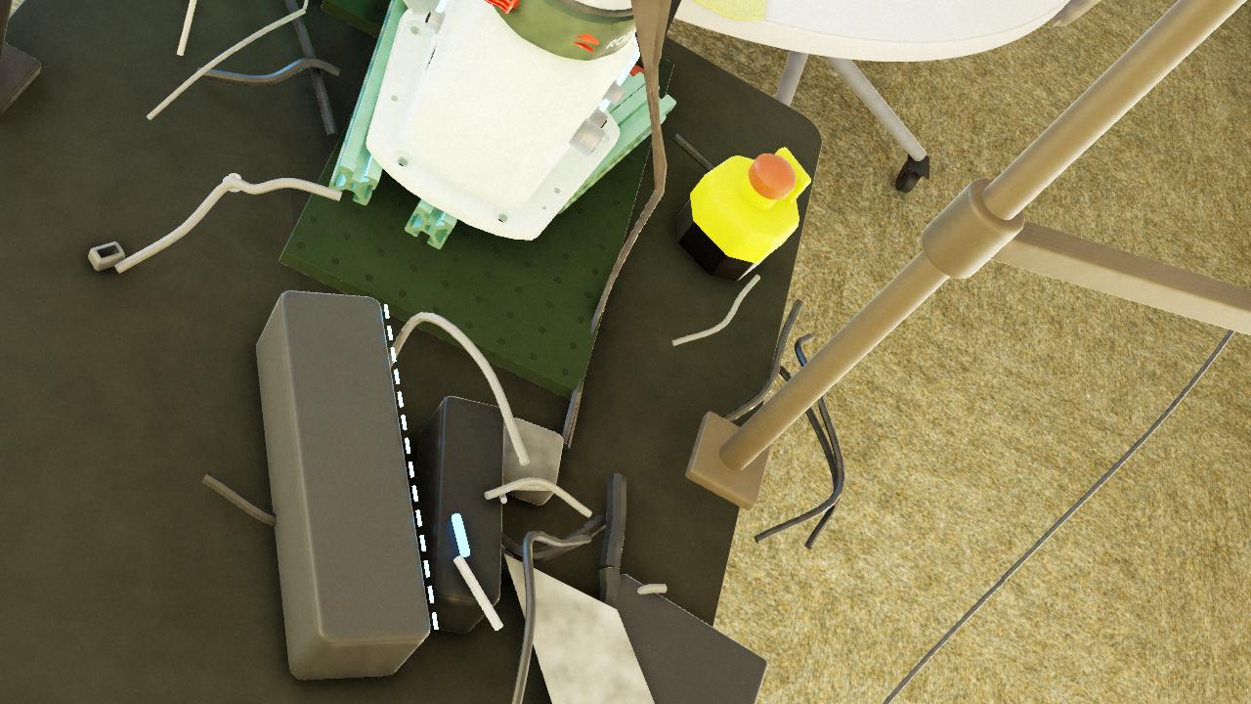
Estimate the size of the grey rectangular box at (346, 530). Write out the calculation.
Physical size ≈ 23.9 cm
Edges: (322, 293), (362, 676)
Apparent size = √((362 − 322)² + (676 − 293)²) = 385 px
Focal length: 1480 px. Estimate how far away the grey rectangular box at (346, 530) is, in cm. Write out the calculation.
Depth = focal length × physical size / apparent size = 1480 × 23.9 / 385 = 91.9 cm
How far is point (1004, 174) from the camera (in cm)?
83.6
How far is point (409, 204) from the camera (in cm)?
107.0
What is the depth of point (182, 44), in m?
1.033
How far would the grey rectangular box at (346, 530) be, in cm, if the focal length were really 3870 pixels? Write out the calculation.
Depth = focal length × physical size / apparent size = 3870 × 23.9 / 385 = 240.2 cm
